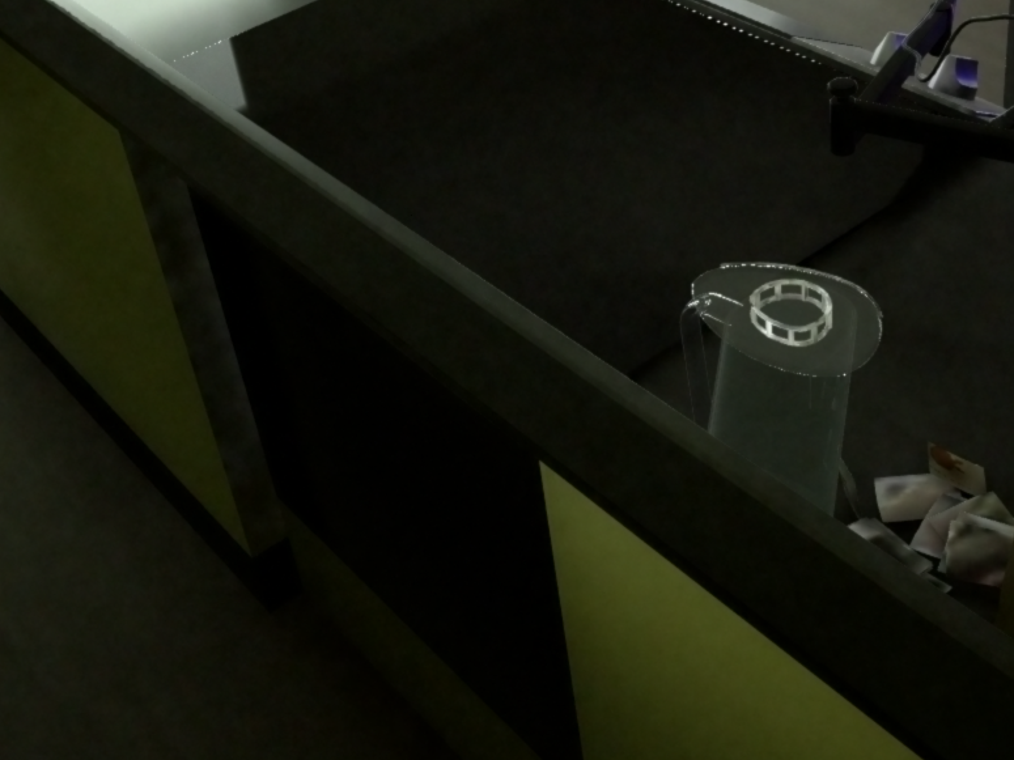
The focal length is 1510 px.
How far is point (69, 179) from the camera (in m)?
1.99
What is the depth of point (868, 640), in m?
0.92
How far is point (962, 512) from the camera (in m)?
1.03
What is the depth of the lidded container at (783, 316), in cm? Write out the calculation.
True size: about 12.5 cm
Opposite edges: (692, 298), (880, 336)
Size in pixels = sqrt((880 - 692)^2 + (336 - 298)^2) = 192 px
Distance from the camera = focal length * true size / size in pixels = 1510 * 12.5 / 192 = 98.3 cm
